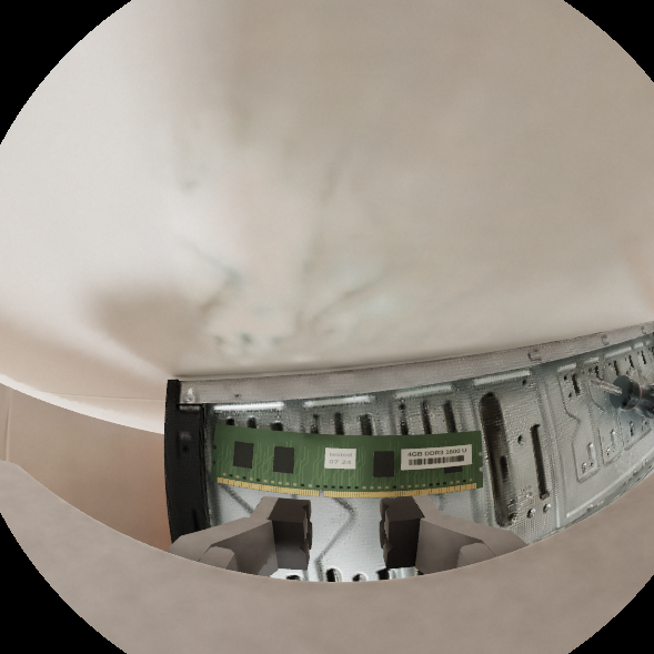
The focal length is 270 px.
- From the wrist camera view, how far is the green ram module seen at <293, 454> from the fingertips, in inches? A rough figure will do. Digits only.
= 2
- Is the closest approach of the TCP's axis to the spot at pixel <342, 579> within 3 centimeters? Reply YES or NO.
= NO
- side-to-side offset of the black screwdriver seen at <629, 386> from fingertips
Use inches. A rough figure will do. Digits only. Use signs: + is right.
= +7
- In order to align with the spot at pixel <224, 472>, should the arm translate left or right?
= left
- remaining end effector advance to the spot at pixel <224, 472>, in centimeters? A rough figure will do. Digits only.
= 4
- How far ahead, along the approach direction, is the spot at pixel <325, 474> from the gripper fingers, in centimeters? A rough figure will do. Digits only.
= 4
